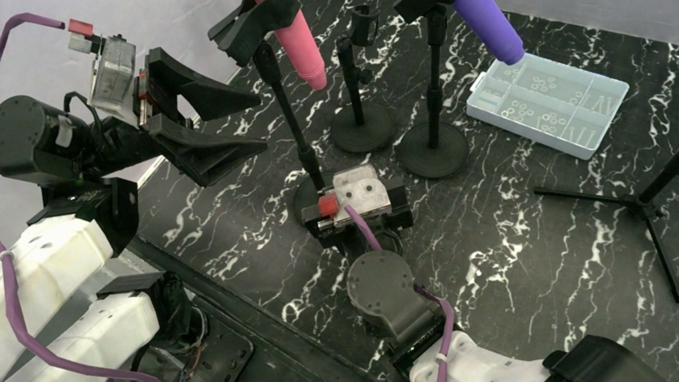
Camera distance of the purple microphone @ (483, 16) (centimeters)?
About 41.5 centimeters
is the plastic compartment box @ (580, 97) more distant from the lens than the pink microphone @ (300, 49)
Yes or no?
Yes
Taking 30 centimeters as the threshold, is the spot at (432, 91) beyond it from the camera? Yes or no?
Yes
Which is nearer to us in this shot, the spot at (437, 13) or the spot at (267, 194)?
The spot at (437, 13)
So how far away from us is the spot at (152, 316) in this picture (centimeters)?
About 46.6 centimeters
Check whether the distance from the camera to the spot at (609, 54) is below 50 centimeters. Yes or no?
No
